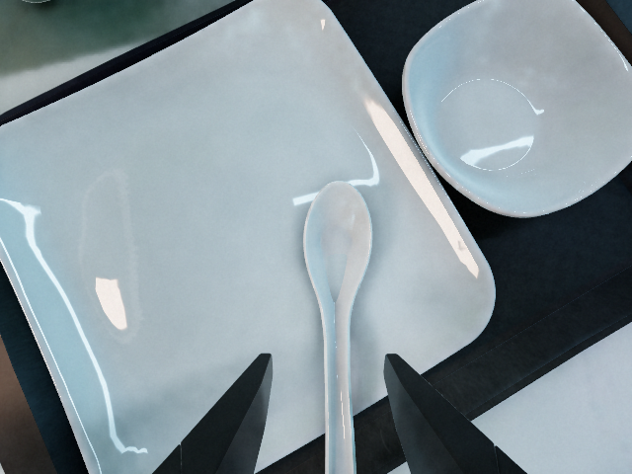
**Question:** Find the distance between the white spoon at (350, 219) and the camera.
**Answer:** Roughly 132 millimetres

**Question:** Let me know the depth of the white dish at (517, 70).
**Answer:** Roughly 149 millimetres

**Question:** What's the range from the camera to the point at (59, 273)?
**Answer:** Roughly 133 millimetres

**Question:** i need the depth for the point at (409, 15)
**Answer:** Roughly 161 millimetres

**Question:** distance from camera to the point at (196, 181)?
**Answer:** Roughly 141 millimetres

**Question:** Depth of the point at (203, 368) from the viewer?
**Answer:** Roughly 132 millimetres

